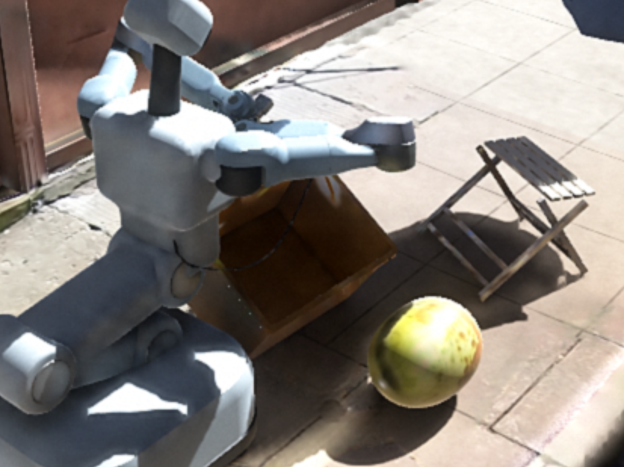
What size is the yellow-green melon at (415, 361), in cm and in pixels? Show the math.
Real size ~ 29.3 cm
Opposite edges: (383, 394), (466, 311)
Apparent size = sqrt((466 - 383)**2 + (394 - 311)**2) = 117 px
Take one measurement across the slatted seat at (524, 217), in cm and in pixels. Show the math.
Real size ~ 41.1 cm
Opposite edges: (476, 279), (564, 167)
Apparent size = sqrt((564 - 476)**2 + (279 - 167)**2) = 142 px
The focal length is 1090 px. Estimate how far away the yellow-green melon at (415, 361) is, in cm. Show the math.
Depth = focal length * real size / apparent size = 1090 * 29.3 / 117 = 273.0 cm
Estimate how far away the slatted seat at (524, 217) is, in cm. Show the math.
Depth = focal length * real size / apparent size = 1090 * 41.1 / 142 = 315.5 cm
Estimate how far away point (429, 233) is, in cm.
340.1
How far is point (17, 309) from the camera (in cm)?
313.6
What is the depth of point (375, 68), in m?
4.423
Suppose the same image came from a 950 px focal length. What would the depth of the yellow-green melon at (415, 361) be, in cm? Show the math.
Depth = focal length * real size / apparent size = 950 * 29.3 / 117 = 237.9 cm
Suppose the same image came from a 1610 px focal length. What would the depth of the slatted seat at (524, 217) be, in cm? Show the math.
Depth = focal length * real size / apparent size = 1610 * 41.1 / 142 = 466.0 cm
